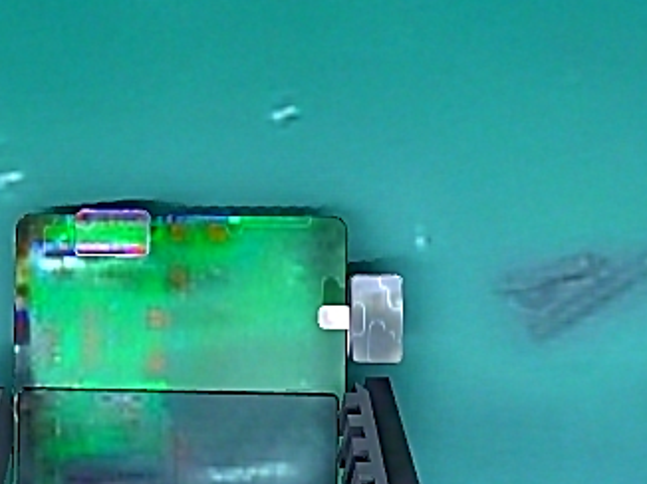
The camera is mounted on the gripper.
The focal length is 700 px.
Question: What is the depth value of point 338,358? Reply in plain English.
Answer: I'd say 115 millimeters.

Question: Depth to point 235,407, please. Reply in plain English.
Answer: It's about 111 millimeters away.

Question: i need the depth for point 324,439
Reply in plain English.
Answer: It's about 113 millimeters away.

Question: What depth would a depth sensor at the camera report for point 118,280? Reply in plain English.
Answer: Roughly 111 millimeters.

